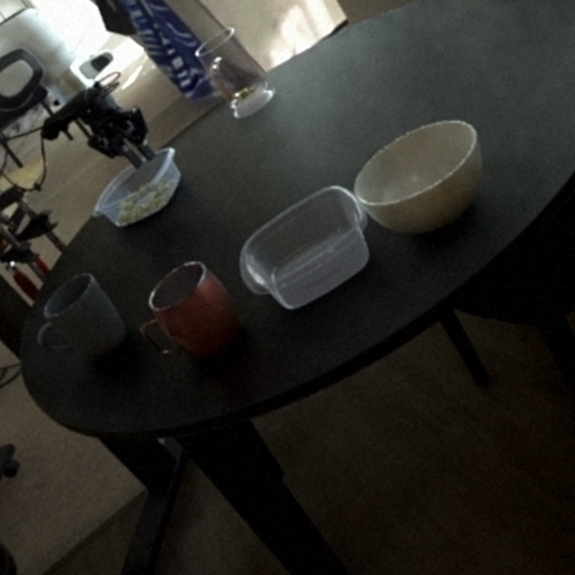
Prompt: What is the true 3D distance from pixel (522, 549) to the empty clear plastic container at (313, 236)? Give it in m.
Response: approximately 0.75 m

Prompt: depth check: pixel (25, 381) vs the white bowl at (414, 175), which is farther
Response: pixel (25, 381)

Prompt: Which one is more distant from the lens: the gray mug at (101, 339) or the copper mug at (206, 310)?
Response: the gray mug

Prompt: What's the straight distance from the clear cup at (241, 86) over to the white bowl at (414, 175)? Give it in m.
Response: approximately 0.66 m

